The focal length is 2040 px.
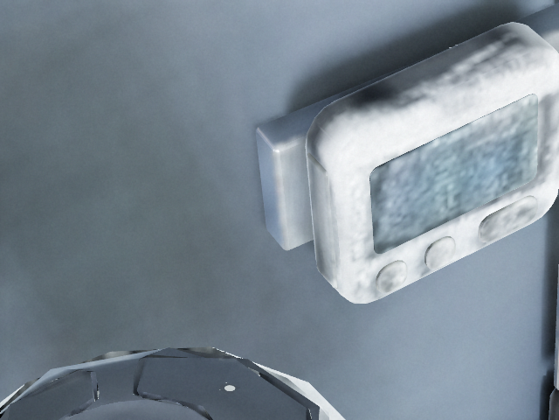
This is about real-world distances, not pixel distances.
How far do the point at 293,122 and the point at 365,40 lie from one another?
29mm

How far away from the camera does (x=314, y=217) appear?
0.545 meters

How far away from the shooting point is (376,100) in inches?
20.75

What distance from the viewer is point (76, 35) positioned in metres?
0.498

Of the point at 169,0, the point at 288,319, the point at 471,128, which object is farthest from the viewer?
the point at 288,319

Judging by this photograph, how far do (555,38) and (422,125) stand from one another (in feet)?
0.200

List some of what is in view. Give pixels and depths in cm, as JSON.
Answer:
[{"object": "white timer", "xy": [376, 198], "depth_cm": 53.5}]

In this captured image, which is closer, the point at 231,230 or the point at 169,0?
the point at 169,0

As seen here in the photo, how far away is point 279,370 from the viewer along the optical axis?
61.0cm

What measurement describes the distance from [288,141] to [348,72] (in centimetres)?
2.8

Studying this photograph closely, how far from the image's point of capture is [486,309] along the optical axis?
2.110 feet

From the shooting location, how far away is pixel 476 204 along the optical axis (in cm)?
55.9

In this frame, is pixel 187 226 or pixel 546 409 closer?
pixel 187 226

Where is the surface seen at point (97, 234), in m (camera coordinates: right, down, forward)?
(-0.048, 0.006, 0.540)

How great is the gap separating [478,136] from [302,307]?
0.087 metres

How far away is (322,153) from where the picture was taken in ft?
1.722

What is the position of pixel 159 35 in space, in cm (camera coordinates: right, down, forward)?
(-3.0, -4.4, 51.1)

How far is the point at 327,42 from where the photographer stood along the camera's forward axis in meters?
0.541
